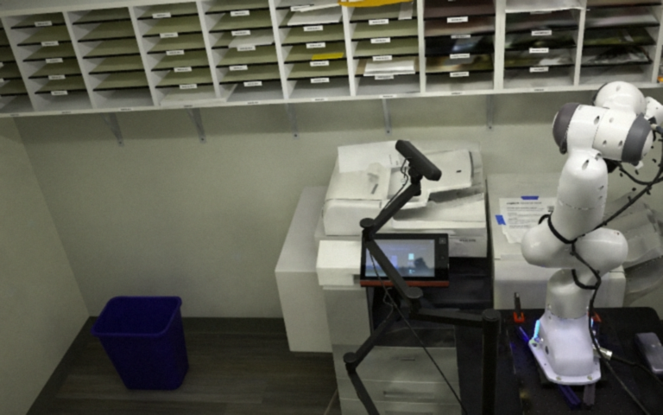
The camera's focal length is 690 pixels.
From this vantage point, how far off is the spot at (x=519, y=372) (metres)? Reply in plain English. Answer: 1.90 metres.
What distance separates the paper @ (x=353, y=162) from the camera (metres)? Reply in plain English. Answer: I'd say 2.54 metres.
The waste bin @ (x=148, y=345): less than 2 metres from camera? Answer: no
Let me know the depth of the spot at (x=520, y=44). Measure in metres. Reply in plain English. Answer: About 2.31 metres.
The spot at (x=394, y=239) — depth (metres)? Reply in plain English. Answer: The camera is 2.29 metres from the spot at (x=394, y=239).
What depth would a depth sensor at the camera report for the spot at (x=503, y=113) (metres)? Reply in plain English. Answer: Approximately 2.72 metres.
